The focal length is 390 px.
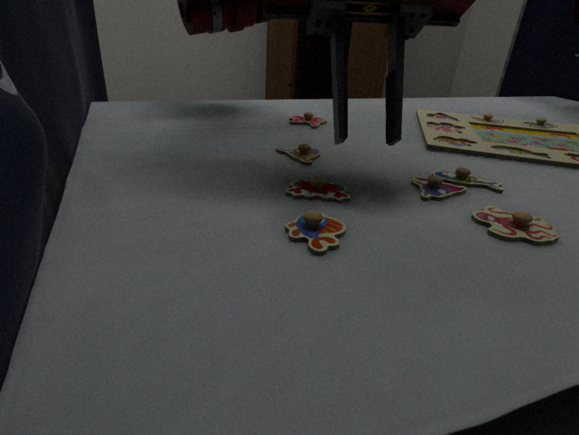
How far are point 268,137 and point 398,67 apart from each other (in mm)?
210

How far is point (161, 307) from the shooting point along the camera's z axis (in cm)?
19.6

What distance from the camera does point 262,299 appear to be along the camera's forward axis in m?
0.206

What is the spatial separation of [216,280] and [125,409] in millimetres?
84

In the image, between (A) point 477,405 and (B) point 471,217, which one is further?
(B) point 471,217

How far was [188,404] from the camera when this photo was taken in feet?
0.490

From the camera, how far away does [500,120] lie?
60.8cm

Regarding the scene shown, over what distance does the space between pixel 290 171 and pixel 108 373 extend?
25.4cm

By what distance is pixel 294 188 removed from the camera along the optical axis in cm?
33.1

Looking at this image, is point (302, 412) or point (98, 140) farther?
point (98, 140)

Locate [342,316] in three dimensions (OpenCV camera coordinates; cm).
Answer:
(2.7, 5.1, 19.8)

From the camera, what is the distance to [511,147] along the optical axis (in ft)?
1.580

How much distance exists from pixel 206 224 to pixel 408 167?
23.4cm

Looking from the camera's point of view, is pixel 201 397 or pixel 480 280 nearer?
pixel 201 397

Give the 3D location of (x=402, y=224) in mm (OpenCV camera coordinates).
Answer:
(86, 5, 292)

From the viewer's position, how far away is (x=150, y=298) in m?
0.202

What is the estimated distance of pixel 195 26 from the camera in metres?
0.508
